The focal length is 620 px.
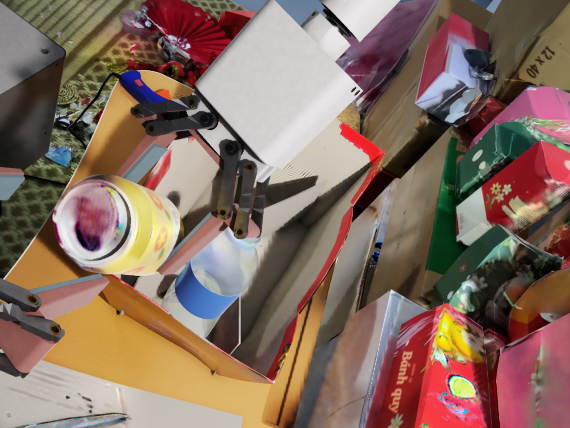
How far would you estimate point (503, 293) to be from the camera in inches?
27.17

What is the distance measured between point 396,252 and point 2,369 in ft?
2.429

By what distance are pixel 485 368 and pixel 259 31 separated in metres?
0.420

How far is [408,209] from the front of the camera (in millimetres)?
1022

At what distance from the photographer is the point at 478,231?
0.838 metres

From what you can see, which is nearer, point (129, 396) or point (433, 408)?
point (433, 408)

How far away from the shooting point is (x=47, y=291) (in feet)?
1.039

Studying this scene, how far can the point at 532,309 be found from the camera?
641 mm

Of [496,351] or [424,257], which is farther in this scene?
[424,257]

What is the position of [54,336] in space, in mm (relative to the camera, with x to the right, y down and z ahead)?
(-106, 56, 290)

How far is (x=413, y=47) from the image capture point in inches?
56.10

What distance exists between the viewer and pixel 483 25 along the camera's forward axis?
1.400m

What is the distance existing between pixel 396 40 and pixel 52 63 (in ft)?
3.269

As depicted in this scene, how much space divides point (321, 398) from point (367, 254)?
0.366 m

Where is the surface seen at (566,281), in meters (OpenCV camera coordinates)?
(0.281, 0.067, 0.620)

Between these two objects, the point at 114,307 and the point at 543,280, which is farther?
the point at 114,307

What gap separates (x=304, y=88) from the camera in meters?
0.412
